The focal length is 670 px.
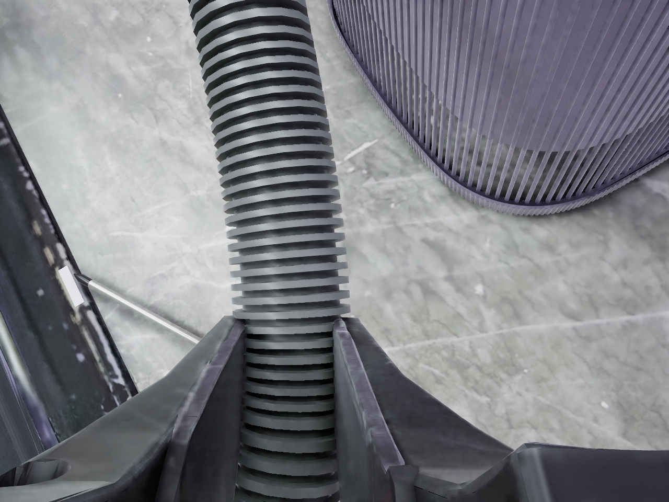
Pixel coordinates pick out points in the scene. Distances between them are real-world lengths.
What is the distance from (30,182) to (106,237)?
0.071 meters

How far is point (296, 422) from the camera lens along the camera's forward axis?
0.132 meters

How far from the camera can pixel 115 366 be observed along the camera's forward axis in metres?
0.446

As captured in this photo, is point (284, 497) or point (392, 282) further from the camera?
point (392, 282)

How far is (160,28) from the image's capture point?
473 mm

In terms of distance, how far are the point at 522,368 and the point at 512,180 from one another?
0.118m

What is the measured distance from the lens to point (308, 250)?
0.440 ft

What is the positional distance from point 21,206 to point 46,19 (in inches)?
5.47

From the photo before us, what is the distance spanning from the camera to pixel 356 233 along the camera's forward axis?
43.1 cm

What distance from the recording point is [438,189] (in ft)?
1.397

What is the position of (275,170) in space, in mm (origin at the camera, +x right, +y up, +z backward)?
(-12, 16, -135)

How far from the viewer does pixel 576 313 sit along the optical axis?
40.3 cm

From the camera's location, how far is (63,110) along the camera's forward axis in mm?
478

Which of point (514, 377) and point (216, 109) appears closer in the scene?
point (216, 109)

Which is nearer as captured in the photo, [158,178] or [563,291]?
[563,291]

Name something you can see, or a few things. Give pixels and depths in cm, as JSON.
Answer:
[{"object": "dark grey ribbed tube", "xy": [288, 237], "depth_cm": 13.3}, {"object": "mesh trash bin", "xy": [504, 92], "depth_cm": 26.9}]

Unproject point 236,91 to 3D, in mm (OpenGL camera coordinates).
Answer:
(-20, 33, -138)

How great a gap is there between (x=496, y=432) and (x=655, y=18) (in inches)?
10.55
